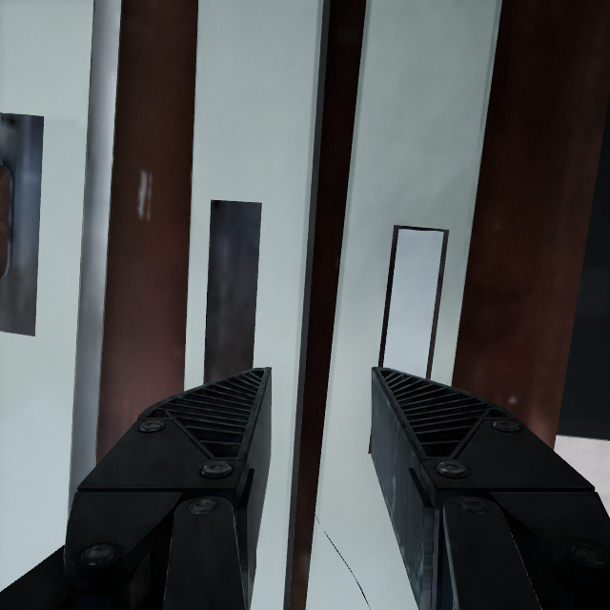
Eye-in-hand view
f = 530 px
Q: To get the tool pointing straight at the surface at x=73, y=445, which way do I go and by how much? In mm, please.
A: 98 millimeters to the left and 36 millimeters down to line up with the surface at x=73, y=445.
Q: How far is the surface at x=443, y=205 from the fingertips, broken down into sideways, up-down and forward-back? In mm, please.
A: Head 39 millimeters to the right, 58 millimeters up and 25 millimeters forward.
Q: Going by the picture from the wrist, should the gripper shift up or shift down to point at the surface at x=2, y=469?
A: Down.
